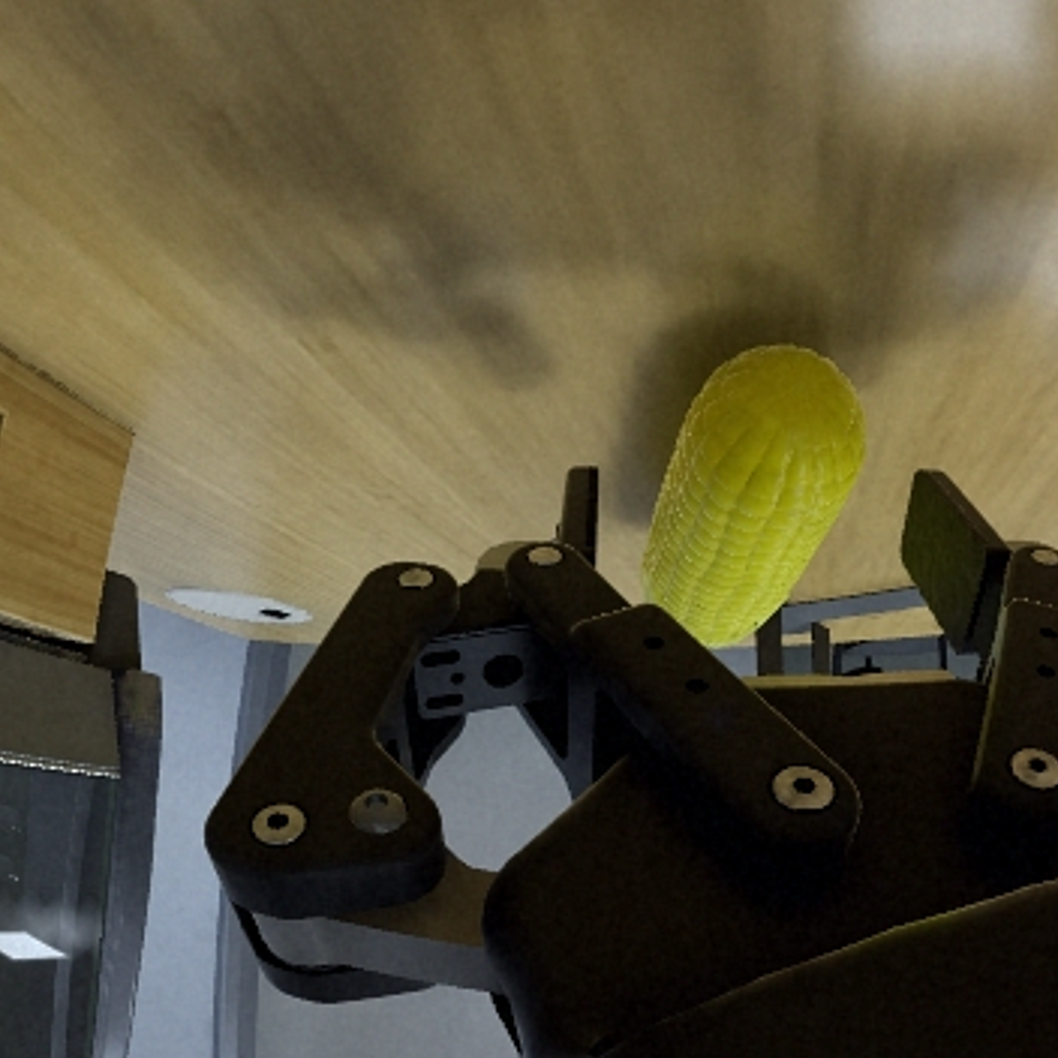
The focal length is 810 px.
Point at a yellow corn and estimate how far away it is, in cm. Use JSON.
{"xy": [773, 455], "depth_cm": 13.9}
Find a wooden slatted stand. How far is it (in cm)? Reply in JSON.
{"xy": [31, 497], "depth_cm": 17.1}
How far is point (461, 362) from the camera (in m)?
0.172
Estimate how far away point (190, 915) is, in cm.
47.9
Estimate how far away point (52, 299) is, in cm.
14.8
